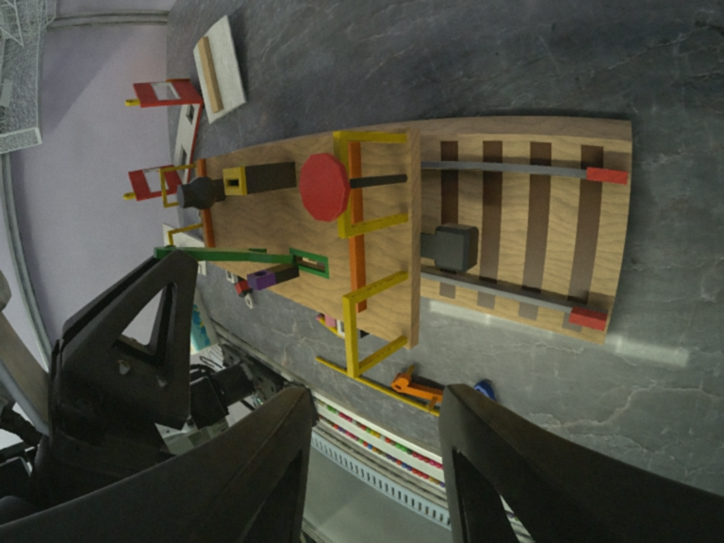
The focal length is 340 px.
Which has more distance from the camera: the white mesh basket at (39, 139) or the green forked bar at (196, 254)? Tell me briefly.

The white mesh basket is the farther one.

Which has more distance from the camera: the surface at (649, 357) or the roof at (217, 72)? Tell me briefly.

The roof at (217, 72) is the farther one.

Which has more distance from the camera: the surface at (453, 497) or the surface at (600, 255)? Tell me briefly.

The surface at (600, 255) is the farther one.

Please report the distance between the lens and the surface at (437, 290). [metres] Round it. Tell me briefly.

Depth: 0.23m.

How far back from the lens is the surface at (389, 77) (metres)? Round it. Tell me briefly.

About 0.23m from the camera.

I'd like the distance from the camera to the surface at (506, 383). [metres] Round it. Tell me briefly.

0.24m.

